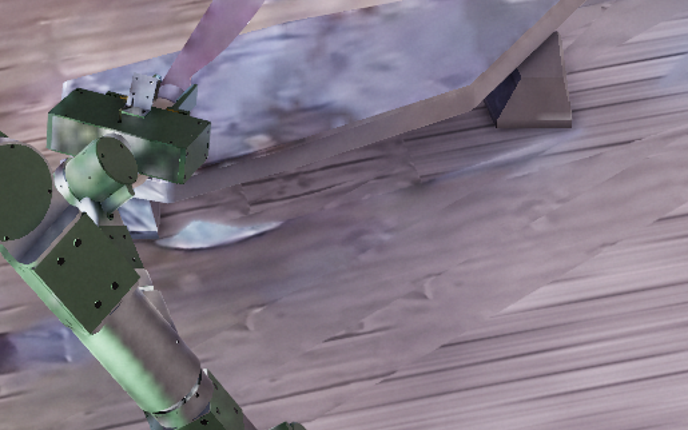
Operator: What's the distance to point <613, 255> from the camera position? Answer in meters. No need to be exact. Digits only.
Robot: 2.3
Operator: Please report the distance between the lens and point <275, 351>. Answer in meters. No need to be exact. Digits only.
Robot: 2.2
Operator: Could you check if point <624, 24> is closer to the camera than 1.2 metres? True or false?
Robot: false
